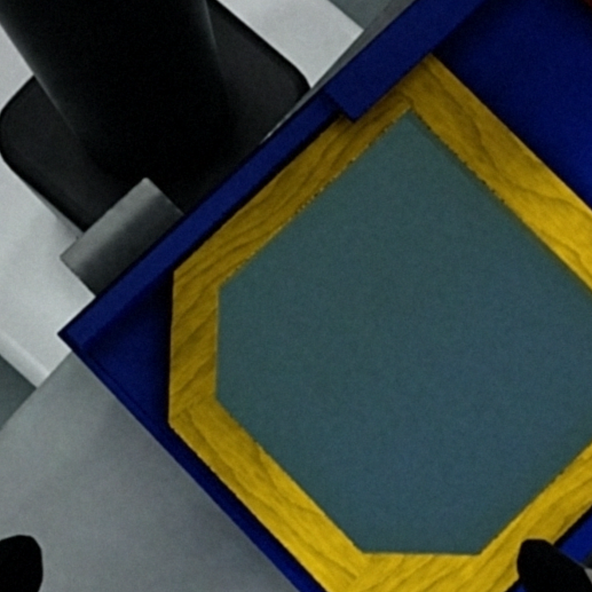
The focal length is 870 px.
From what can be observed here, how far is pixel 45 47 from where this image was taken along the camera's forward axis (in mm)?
507

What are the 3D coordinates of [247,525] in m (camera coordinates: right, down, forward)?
(-0.013, 0.064, 0.236)

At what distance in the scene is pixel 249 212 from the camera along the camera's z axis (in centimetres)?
24.8

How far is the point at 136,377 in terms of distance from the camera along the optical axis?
0.807ft

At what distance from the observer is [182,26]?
540mm

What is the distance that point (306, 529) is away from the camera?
0.751 ft

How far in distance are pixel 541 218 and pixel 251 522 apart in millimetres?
117

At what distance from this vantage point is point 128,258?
0.863 ft

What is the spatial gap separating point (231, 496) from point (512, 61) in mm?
150

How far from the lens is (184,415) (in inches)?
9.31

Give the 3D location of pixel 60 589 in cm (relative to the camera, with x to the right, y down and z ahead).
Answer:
(-8.6, 10.6, 30.6)

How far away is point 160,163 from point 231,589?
428 millimetres

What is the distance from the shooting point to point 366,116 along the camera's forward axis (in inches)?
9.98

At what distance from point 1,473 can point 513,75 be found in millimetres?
221

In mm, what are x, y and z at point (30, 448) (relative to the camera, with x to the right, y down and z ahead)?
(-98, 56, 317)

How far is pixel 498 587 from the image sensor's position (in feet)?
0.735
